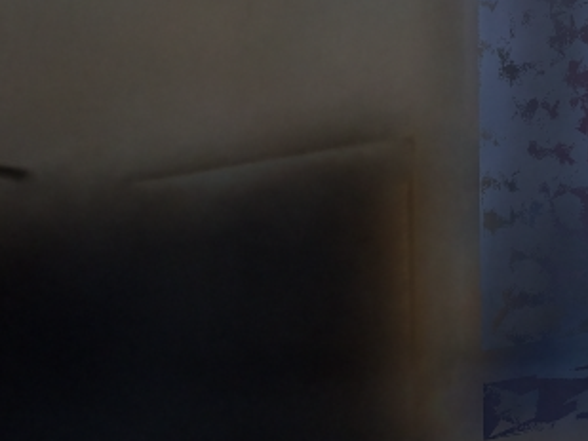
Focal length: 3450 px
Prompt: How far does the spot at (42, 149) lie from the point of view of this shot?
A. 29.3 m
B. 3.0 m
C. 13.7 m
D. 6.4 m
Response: B

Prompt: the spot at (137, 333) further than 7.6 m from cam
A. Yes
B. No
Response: B

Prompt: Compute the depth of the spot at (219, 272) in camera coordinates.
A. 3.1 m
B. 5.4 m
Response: A

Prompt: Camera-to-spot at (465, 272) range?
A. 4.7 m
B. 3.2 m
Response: B

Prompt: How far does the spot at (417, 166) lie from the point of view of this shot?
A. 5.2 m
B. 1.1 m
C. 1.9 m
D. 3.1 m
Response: D

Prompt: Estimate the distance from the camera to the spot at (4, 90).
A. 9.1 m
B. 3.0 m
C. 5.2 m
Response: B

